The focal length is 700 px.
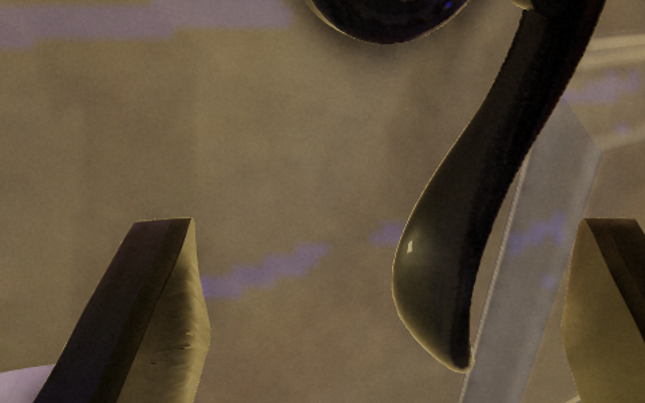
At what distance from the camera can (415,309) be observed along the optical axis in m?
0.158

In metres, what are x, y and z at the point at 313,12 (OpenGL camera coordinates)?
(-0.002, 0.044, -0.163)

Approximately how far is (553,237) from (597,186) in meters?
0.027

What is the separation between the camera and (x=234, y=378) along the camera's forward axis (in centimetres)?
20.8

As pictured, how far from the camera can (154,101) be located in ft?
0.498

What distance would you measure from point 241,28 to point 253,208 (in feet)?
0.156

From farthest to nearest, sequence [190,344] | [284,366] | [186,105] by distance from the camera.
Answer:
1. [284,366]
2. [186,105]
3. [190,344]

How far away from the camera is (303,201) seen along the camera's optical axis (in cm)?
18.9

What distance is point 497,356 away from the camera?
31.3cm

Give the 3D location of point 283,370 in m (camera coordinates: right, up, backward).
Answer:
(-0.012, -0.053, -0.219)

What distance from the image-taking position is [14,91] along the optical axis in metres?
0.135

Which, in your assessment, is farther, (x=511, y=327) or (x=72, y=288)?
(x=511, y=327)

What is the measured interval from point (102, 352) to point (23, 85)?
0.082 m

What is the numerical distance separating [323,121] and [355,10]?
0.031m

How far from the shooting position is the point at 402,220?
21.7 centimetres

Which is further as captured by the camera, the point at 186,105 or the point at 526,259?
the point at 526,259

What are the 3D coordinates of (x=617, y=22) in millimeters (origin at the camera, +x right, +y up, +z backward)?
(100, 61, -230)

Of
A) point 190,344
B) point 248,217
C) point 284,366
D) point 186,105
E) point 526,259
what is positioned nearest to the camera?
point 190,344

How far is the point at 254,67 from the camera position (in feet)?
0.529

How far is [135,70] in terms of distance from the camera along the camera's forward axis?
0.146m

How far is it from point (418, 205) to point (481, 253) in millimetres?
18

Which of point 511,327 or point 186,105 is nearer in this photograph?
point 186,105

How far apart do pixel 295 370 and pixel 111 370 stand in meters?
0.158
